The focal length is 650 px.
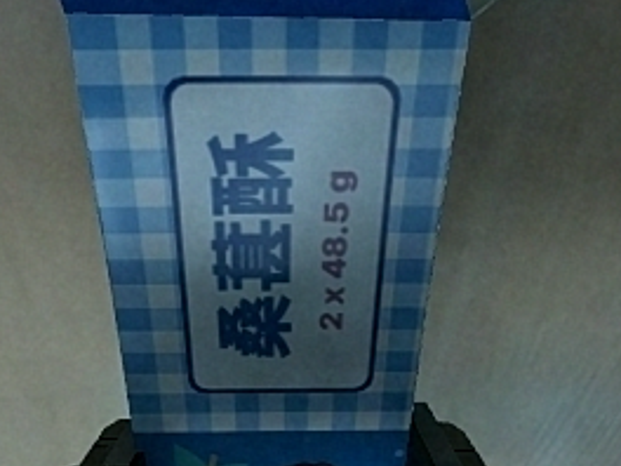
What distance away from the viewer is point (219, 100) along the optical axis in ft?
0.309

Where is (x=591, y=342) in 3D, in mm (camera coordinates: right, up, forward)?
(98, -39, 232)

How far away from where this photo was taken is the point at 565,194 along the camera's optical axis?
0.190 metres

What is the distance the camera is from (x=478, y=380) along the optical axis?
0.244m

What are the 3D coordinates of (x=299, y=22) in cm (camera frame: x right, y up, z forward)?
(-0.2, 2.7, 9.0)

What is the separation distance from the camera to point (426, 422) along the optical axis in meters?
0.137

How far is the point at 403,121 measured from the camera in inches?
3.79

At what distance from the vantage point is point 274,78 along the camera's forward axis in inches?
3.67

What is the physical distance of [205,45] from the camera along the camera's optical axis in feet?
0.299

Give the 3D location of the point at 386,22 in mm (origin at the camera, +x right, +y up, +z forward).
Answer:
(10, 27, 90)

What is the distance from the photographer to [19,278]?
0.204 m

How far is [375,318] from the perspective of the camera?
11.0 cm
